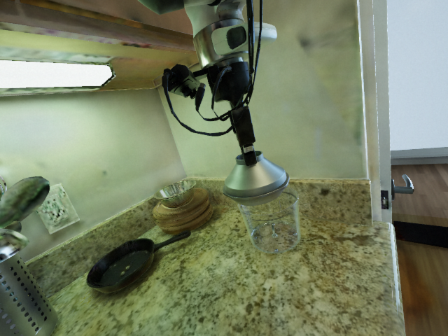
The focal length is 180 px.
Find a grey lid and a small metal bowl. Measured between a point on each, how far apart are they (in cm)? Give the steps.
Grey lid: at (274, 180), depth ≈ 32.5 cm
Small metal bowl: at (172, 199), depth ≈ 53.2 cm
Gap across the image ≈ 25.0 cm
Depth gap = 53.2 - 32.5 = 20.7 cm
Distance = √(gap across the image² + depth gap²) = √(25.0² + 20.7²) = 32.5 cm
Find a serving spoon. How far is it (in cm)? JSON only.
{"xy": [29, 192], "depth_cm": 34.6}
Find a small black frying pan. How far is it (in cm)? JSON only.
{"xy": [139, 257], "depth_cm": 49.8}
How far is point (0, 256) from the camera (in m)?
0.233
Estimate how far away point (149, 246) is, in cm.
51.4
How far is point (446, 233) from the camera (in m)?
1.332
